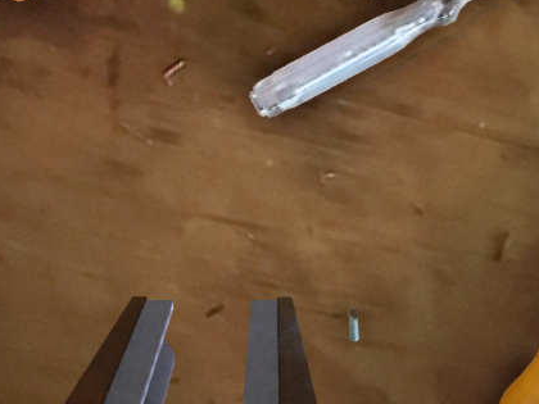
Checking alignment with the clear screwdriver @ 334,55: does the arm go left or right?
right

Teleop check: in the wrist view, should I jog up or down to line up with the clear screwdriver @ 334,55, and how far?
up by 75 mm

does the gripper's pointing line pass within 19 mm of point 330,227
no

